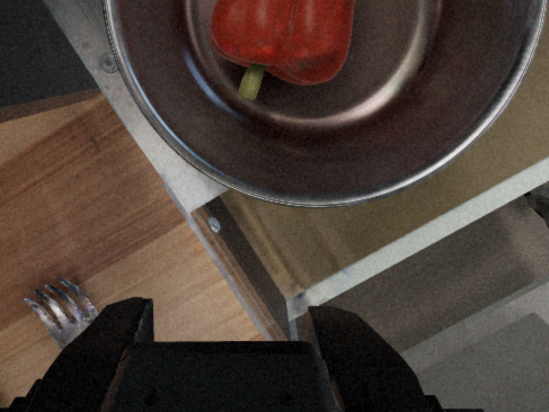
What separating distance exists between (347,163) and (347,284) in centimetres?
15.5

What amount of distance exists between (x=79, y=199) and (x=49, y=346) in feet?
0.23

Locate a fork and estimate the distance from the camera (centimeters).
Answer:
(71,327), 24.1 centimeters

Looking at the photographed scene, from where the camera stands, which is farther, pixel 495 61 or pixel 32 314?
pixel 32 314

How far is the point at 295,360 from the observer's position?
75 millimetres

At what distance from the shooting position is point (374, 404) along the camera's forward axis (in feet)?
0.33

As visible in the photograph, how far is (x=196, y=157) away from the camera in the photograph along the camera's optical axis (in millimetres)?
156

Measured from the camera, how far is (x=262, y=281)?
0.29 m

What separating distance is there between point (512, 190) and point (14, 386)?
0.27 m

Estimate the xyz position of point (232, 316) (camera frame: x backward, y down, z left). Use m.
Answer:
(-0.245, 0.048, 0.018)

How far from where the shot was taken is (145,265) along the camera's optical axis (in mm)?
237

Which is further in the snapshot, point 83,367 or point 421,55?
point 421,55

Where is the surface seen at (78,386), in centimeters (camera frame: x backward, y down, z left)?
(-10.4, 3.3, 3.6)

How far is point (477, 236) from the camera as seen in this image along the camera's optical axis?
786 millimetres

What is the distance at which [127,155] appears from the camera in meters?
0.23

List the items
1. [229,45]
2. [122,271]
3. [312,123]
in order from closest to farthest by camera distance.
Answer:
[229,45] → [312,123] → [122,271]

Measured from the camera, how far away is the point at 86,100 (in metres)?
0.22

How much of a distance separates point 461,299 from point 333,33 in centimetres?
72.3

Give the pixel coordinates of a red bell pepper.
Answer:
(293,18)
